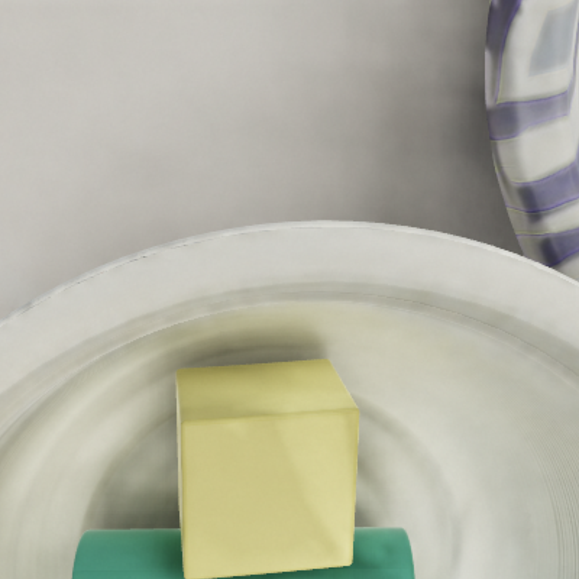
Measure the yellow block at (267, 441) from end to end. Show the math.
Real span ≈ 3.8 cm
Opposite edges: (262, 363), (276, 572)
Span in the image = √((276 - 262)² + (572 - 363)²) = 209 px
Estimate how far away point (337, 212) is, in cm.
19.1
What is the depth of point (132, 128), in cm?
18.4
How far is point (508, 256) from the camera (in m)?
0.134
